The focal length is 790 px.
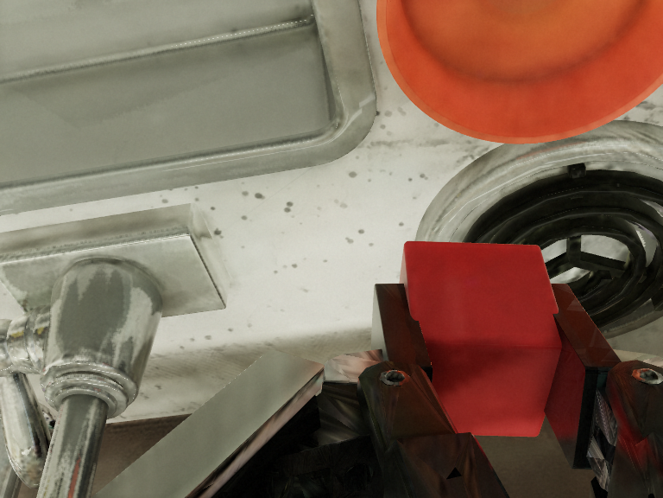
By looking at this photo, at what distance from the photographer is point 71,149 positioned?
1.066 feet

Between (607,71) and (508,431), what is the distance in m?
0.13

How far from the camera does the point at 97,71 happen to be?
1.162 feet

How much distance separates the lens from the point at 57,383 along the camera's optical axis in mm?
296

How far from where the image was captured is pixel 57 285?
1.064 feet

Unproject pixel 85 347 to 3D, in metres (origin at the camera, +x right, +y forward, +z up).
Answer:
(-0.093, 0.299, -0.037)

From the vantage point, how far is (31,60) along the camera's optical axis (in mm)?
356

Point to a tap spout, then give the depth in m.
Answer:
(62, 475), 0.276 m

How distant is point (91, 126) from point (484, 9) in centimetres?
17.5

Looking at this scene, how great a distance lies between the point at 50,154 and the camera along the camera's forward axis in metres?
0.33

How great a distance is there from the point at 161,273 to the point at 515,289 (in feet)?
0.68

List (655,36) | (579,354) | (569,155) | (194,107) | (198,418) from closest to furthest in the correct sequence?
(198,418) → (579,354) → (655,36) → (569,155) → (194,107)

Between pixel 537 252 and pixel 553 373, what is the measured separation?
0.03 meters

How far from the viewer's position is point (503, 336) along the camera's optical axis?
0.15m

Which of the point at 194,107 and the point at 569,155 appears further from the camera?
the point at 194,107

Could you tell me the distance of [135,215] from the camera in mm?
332

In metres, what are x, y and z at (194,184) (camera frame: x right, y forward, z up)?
(-0.055, 0.318, 0.026)

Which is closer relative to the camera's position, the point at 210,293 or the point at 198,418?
the point at 198,418
